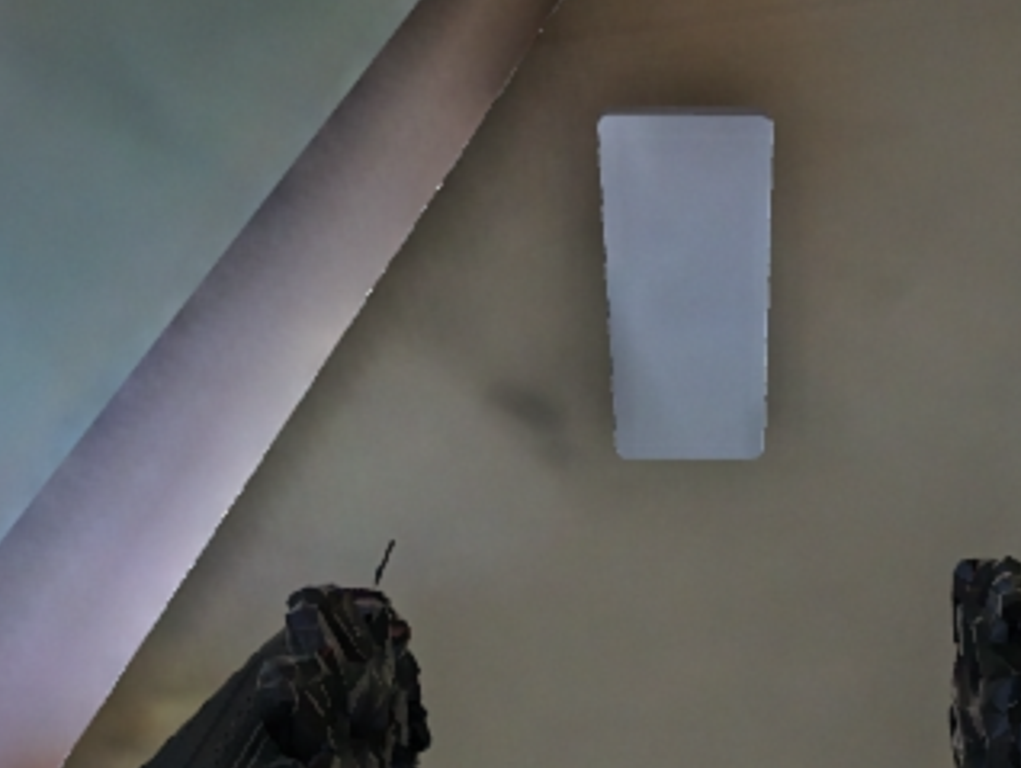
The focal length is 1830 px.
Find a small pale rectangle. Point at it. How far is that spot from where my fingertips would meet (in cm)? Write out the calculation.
Where the fingertips would meet: pixel (677, 670), depth ~ 9.9 cm
Small pale rectangle: pixel (682, 316), depth ~ 14.0 cm
Forward = object depth - fingertip depth = 14.0 - 9.9 = 4.1 cm
Right of the fingertips ~ -0.1 cm
Down from the fingertips ~ -2.0 cm
Distance = sqrt(forward**2 + right**2 + down**2) = sqrt(4.1**2 + (-0.1)**2 + (-2.0)**2) = 4.6 cm
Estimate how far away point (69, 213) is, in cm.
12.2
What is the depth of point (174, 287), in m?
0.126
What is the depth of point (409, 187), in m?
0.130
